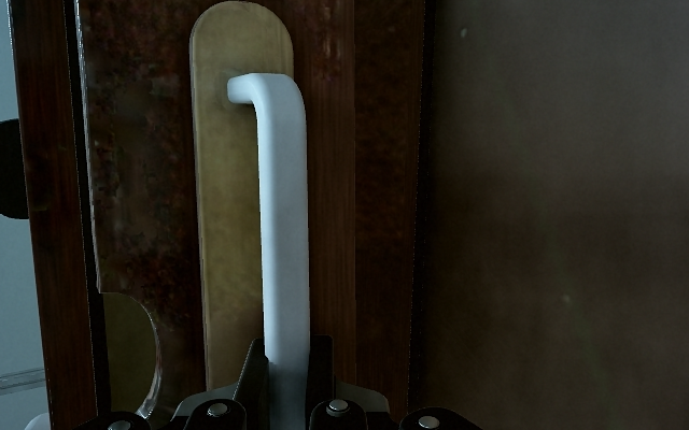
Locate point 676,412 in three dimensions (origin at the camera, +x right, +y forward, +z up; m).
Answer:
(0.127, 0.213, -0.076)

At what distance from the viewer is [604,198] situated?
0.23m

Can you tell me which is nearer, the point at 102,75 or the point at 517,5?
the point at 102,75

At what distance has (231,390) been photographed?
13.5cm

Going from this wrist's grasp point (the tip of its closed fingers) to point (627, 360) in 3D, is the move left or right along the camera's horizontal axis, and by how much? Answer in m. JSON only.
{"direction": "right", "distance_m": 0.131}

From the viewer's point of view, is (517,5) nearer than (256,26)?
No

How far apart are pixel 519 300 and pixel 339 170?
0.469 ft

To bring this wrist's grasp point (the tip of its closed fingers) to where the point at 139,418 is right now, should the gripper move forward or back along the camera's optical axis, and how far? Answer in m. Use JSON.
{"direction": "back", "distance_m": 0.049}

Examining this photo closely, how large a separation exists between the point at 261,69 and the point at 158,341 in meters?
0.09

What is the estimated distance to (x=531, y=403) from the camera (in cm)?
27.8

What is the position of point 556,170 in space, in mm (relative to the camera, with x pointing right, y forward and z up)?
(96, 253, 20)

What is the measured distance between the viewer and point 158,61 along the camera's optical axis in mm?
151

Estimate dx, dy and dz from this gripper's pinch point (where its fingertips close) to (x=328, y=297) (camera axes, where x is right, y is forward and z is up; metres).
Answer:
(0.010, 0.025, 0.017)

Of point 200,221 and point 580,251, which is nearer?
point 200,221

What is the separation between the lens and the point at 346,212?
186 millimetres

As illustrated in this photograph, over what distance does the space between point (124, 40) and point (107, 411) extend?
1.230 feet

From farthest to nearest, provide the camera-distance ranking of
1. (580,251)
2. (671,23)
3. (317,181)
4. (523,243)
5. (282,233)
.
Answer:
1. (523,243)
2. (580,251)
3. (671,23)
4. (317,181)
5. (282,233)

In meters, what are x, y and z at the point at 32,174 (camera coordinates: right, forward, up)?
(-0.129, 0.231, 0.017)

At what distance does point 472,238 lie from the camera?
0.30 meters

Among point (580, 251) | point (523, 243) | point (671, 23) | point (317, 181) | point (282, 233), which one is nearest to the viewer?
point (282, 233)

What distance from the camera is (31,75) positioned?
22.5 cm

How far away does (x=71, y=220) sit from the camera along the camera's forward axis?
0.24 m

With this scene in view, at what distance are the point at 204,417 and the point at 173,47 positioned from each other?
0.319 feet

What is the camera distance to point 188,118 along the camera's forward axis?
0.516 ft

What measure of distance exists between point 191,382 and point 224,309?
0.083 ft

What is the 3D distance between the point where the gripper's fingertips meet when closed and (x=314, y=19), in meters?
0.11

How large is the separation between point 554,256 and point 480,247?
4.9cm
